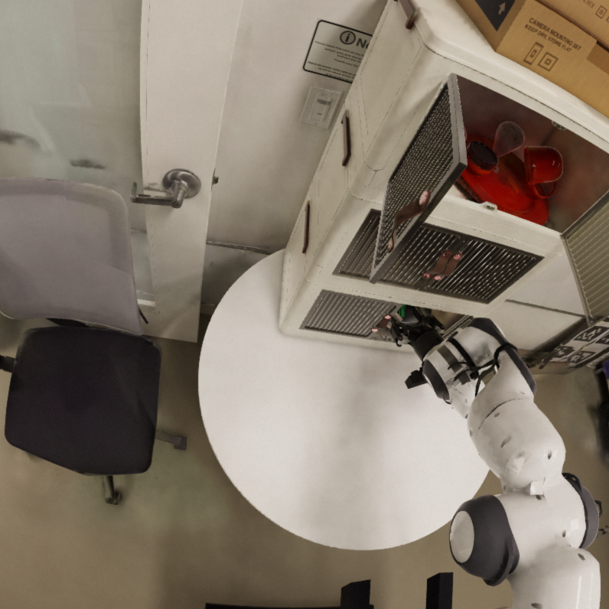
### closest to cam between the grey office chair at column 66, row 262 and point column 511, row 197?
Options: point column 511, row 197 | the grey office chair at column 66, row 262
point column 511, row 197

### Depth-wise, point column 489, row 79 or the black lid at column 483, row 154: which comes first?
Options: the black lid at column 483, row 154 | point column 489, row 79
point column 489, row 79

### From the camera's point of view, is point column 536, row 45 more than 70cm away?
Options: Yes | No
No

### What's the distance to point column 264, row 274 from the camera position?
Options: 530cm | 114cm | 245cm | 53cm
114cm

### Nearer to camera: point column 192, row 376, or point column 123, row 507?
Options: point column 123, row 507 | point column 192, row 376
point column 123, row 507

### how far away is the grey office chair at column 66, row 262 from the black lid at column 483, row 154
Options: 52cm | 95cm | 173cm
95cm

